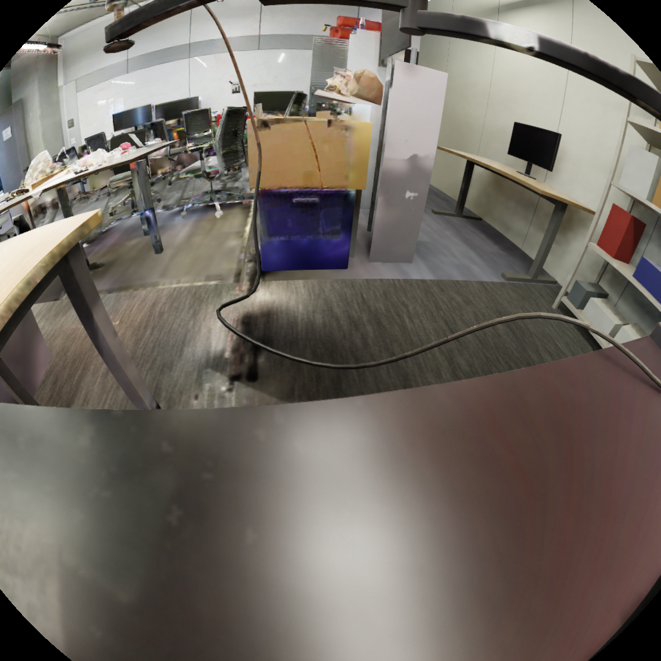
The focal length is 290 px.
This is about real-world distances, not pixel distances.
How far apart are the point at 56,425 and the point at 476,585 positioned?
177 mm

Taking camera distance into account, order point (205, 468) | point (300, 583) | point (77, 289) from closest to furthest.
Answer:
point (300, 583) → point (205, 468) → point (77, 289)

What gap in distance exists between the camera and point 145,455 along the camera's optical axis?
0.281 feet

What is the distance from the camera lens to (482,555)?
0.216ft

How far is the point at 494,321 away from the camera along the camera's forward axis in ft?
0.61

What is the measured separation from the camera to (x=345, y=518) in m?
0.08

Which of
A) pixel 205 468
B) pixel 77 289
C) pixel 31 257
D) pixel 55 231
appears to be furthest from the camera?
pixel 77 289

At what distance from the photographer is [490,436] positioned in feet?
0.33

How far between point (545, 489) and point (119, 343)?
0.61 metres

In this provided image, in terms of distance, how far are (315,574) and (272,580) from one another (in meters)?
0.01

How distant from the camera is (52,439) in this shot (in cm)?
7.9

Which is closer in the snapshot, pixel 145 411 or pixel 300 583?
pixel 300 583

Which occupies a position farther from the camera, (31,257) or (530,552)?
(31,257)

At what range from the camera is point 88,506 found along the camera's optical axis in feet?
0.21

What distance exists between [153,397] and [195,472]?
622 mm

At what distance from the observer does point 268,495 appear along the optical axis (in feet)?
0.27

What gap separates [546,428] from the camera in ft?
0.34

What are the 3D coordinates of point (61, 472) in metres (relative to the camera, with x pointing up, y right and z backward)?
(-0.057, -0.108, -0.070)

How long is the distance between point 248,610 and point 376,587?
1.50 inches

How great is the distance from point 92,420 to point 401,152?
1.69m

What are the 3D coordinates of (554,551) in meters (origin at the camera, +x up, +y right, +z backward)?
(-0.082, 0.083, -0.061)

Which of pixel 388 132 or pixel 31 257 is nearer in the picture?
pixel 31 257

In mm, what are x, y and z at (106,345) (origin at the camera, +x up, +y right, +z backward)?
(-26, -401, -410)
